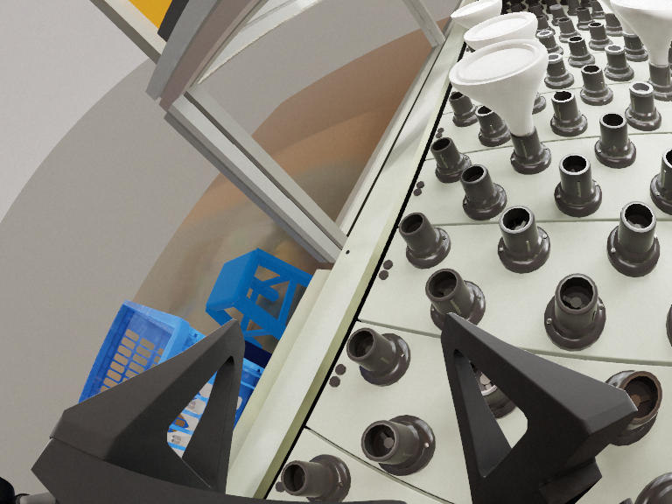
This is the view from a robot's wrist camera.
The estimated depth of the blue stool seen at (230, 279) from the camera is 1.391 m.
distance from the blue stool seen at (230, 279) to the white flared cone seen at (520, 62) is roughly 1.392 m
The estimated depth of the blue crate seen at (147, 320) from the camera is 0.833 m.
In terms of distance to the camera, between the spot at pixel (590, 353) and the white flared cone seen at (520, 62) the larger belongs to the white flared cone seen at (520, 62).
The distance from the camera to the spot at pixel (440, 381) comes out to 0.257 m.
